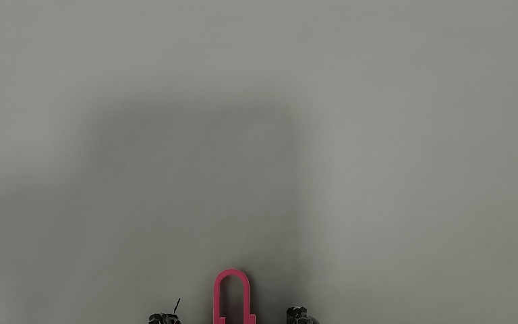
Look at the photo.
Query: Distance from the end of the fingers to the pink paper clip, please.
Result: 0.01 m
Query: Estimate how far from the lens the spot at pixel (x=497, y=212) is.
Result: 0.11 m
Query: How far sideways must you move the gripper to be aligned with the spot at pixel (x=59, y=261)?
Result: 0.03 m to the left
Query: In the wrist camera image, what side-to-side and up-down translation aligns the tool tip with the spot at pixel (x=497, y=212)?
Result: 0.05 m to the right; 0.01 m up
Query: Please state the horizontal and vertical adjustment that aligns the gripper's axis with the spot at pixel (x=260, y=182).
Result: 0.00 m to the right; 0.02 m up
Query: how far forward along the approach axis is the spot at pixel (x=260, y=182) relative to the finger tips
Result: 0.02 m
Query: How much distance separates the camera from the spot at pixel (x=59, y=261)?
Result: 0.11 m
